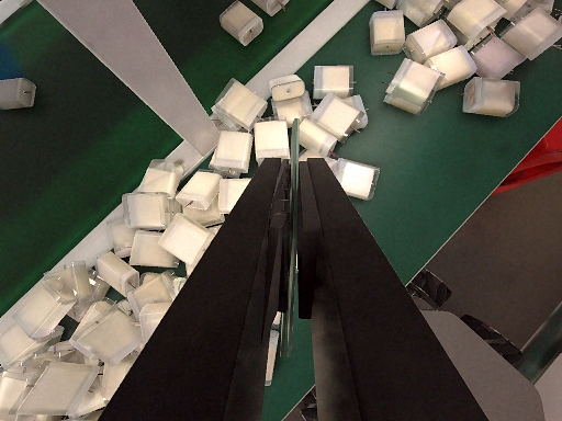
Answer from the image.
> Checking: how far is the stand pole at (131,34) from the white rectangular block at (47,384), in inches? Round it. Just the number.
13
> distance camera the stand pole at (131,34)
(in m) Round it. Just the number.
0.13
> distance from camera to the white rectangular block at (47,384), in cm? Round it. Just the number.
21
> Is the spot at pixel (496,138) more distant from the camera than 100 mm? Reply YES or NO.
YES
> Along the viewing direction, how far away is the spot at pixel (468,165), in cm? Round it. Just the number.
26
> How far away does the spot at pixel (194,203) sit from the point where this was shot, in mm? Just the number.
249
